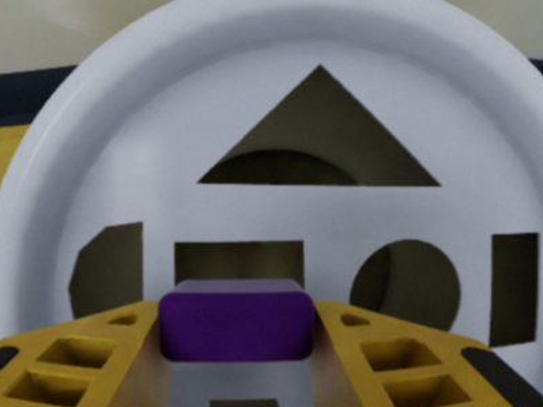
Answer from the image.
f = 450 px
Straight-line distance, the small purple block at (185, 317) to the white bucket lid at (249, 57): 7.4 cm.
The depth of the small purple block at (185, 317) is 7.9 cm.
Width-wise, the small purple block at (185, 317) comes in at 2.9 cm.
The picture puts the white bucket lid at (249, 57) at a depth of 12.4 cm.
